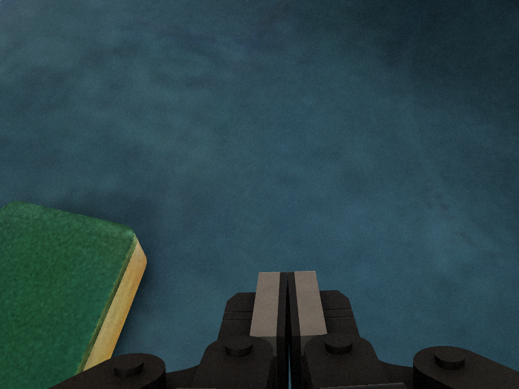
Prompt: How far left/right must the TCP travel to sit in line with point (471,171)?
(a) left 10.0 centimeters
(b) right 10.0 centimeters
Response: b

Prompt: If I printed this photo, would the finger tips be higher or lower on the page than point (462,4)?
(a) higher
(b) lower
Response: b

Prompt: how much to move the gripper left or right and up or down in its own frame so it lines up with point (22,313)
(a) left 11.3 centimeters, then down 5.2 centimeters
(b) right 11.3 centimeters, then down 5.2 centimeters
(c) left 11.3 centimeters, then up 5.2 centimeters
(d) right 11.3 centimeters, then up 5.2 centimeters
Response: a

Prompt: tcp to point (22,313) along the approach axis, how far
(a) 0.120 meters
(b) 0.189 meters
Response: a

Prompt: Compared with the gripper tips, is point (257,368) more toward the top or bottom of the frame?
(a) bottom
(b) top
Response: a

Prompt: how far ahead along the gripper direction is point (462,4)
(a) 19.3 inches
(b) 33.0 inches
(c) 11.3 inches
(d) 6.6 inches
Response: c

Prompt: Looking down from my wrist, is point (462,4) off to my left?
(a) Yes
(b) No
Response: b

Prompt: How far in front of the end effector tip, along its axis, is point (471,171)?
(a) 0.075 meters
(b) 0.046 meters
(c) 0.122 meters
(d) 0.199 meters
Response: d

